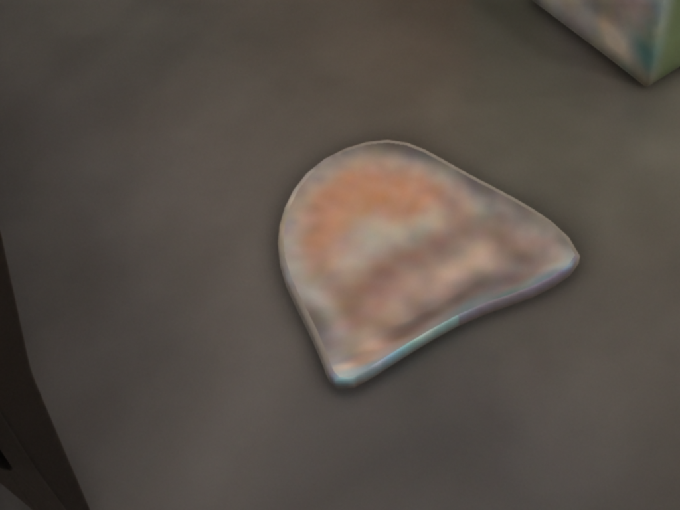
Tell me how far into the scene point (x=375, y=311) sits, measured from the camera. No need to be exact. Answer in a sentence.
I'd estimate 10 inches.

Using depth, how far is point (x=212, y=289) from point (x=498, y=178)? No need to be exact. Tell me briefly.
Straight line: 3 inches.

Estimate the distance from the camera to point (x=71, y=299). No need to be exact. Answer in a sentence.
It's roughly 10 inches from the lens.

How far into the scene is the flat fan-shaped trinket @ (x=376, y=279), counting from the camera? No need to be exact. Tell me briefly.
Somewhere near 10 inches.

Which is the more faraway one, point (x=621, y=135) or point (x=323, y=398)? Answer in a sentence.
That's point (x=621, y=135).

